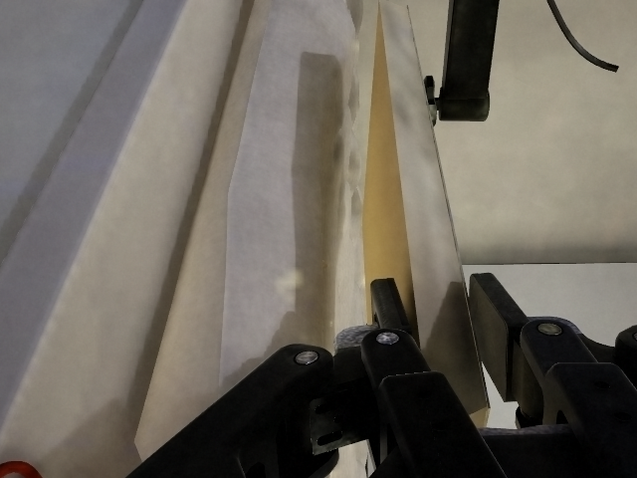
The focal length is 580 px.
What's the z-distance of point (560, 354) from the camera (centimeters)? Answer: Close to 11.6 cm.
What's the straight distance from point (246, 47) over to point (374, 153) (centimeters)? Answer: About 8.9 cm apart.
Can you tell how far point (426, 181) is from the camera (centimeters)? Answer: It's about 19.8 cm away.
